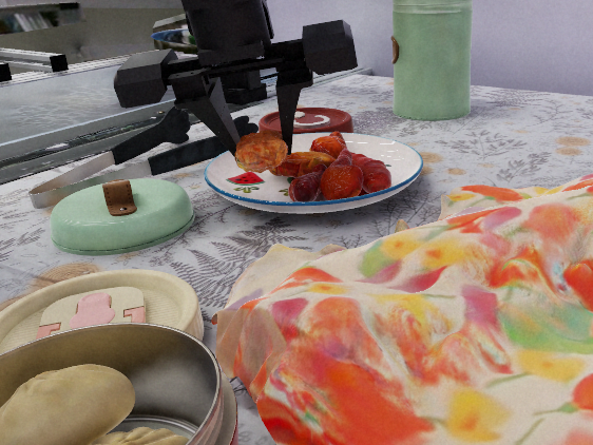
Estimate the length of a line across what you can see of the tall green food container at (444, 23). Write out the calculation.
Actual size ~ 10.2 cm
Opposite edges: (392, 55), (470, 55)
Size in pixels = 470 - 392 = 78 px
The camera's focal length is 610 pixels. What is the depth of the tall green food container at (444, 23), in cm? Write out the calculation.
Depth = focal length * actual size / size in pixels = 610 * 10.2 / 78 = 79.8 cm
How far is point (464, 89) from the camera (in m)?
0.813
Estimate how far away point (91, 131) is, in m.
0.776
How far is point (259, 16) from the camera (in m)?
0.465
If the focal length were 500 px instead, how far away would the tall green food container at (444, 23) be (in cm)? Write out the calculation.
Depth = focal length * actual size / size in pixels = 500 * 10.2 / 78 = 65.4 cm
